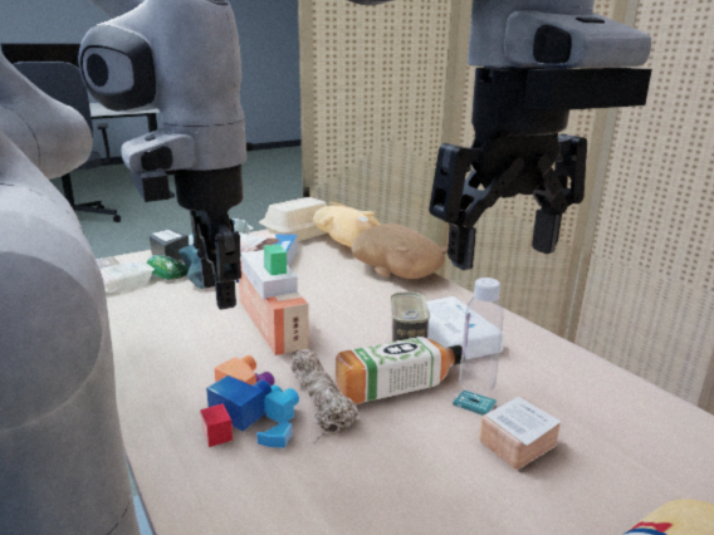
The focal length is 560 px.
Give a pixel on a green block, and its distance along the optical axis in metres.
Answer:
(274, 251), 0.902 metres

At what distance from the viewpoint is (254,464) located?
66.7cm

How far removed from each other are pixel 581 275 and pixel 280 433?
1.436 m

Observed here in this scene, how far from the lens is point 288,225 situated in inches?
53.51

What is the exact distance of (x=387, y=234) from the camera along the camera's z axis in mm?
1164

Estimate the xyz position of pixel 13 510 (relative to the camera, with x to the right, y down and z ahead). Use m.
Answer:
(-0.212, 0.150, 0.342)

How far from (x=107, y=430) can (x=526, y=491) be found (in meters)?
0.464

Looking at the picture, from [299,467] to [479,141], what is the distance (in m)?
0.435

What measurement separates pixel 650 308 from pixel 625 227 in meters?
0.246

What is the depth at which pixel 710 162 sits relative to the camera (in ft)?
4.715

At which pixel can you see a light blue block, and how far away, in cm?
[278, 436], 68.7 cm

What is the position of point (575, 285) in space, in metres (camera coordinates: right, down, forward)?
(0.726, 0.060, 1.878)

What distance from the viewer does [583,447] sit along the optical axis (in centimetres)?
70.5

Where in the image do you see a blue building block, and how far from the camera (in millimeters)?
[243, 415], 713 millimeters

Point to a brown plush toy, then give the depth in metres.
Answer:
[424, 254], 1.125 metres

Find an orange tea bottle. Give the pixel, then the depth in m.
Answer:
[372, 368], 0.761 m

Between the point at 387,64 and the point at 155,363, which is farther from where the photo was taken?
the point at 387,64

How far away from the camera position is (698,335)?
1.552 m

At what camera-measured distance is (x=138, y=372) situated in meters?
0.845

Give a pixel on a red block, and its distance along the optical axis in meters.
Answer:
[220, 431], 0.691 meters

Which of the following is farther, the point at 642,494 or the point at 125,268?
the point at 125,268

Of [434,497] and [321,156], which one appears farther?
[321,156]

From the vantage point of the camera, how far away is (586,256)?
1.818 m
